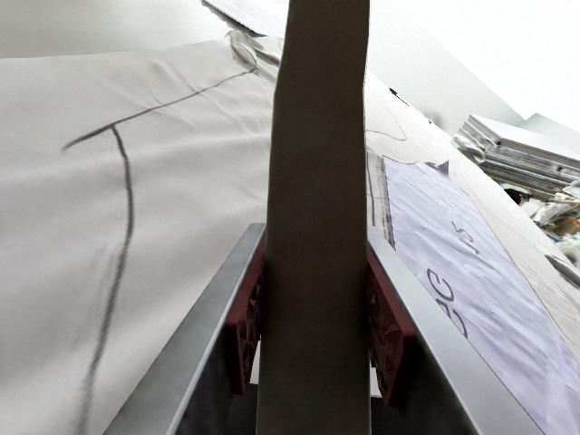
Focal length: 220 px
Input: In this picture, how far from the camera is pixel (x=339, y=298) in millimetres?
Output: 50
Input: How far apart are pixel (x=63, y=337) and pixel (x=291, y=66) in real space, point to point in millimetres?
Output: 139
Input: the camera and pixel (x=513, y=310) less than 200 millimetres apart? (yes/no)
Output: no
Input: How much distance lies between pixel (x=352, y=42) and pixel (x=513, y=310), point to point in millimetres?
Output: 450
